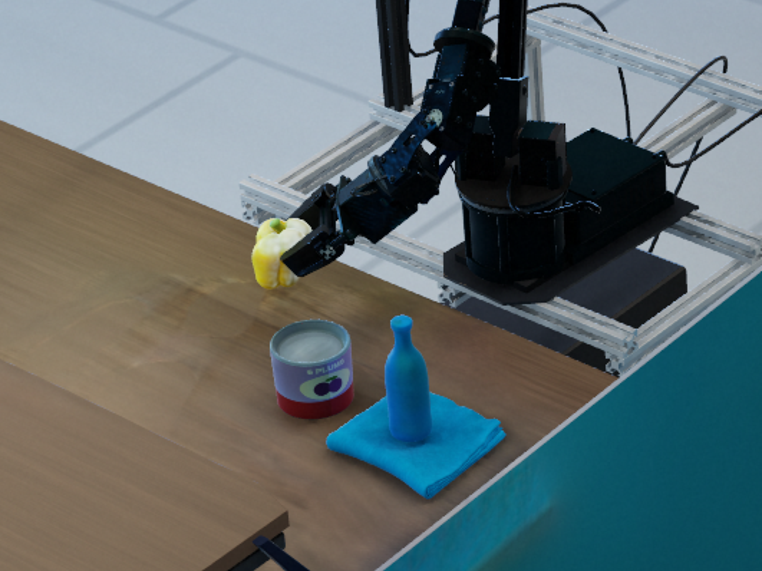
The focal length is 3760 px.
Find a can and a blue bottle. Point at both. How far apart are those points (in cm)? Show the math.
Can: pixel (302, 369), depth ≈ 303.9 cm
Blue bottle: pixel (409, 383), depth ≈ 297.0 cm
Gap across the image ≈ 8.4 cm
Depth gap = 303.9 - 297.0 = 6.9 cm
Straight-line distance = √(gap across the image² + depth gap²) = √(8.4² + 6.9²) = 10.9 cm
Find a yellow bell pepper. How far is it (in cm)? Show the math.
Position in the image: (276, 244)
Edges: (269, 289), (287, 219)
Apparent size = √((287 - 269)² + (289 - 219)²) = 72 px
Physical size ≈ 6.0 cm
Depth = focal length · physical size / apparent size = 3760 · 6.0 / 72 = 313.3 cm
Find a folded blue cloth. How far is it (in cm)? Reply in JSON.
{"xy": [444, 454], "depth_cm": 299.2}
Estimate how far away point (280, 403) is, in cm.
307.9
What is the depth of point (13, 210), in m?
3.394
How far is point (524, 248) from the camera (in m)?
3.249
